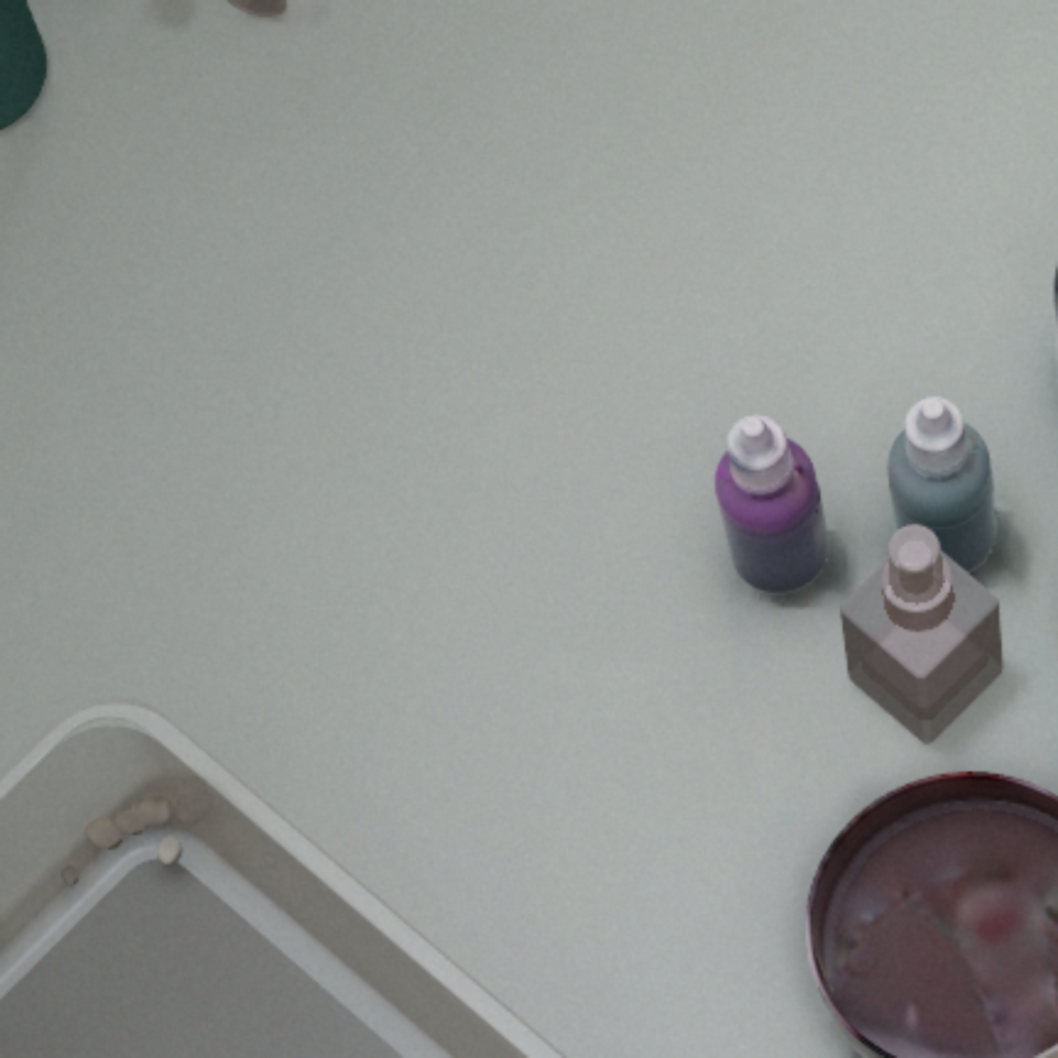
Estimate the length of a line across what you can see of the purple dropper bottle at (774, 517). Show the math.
Real span ≈ 3.1 cm
Edges: (722, 528), (822, 508)
Apparent span = √((822 - 722)² + (528 - 508)²) = 102 px
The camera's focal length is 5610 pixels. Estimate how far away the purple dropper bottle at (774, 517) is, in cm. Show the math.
Distance = focal length × real span / apparent span = 5610 × 3.1 / 102 = 170.5 cm
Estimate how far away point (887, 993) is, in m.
1.67
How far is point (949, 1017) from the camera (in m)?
1.67
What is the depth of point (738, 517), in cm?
168.4
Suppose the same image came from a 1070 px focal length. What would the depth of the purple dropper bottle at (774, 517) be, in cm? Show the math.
Distance = focal length × real span / apparent span = 1070 × 3.1 / 102 = 32.5 cm
